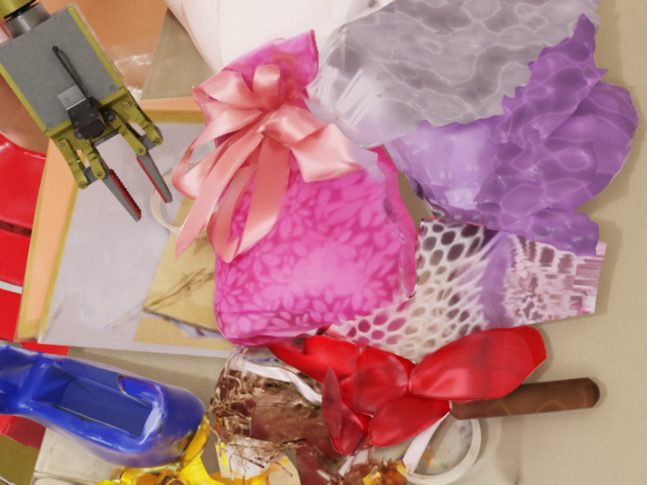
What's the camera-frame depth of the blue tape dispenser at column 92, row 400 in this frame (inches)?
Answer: Approximately 32.8 inches.
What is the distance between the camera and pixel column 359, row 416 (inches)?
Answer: The depth is 29.4 inches.
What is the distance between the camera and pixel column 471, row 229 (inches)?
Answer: That's 31.3 inches.
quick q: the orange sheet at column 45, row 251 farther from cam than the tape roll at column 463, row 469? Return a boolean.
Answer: true
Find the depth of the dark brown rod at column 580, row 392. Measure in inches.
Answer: 28.6 inches, roughly.
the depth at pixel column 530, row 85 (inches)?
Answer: Somewhere near 31.0 inches.
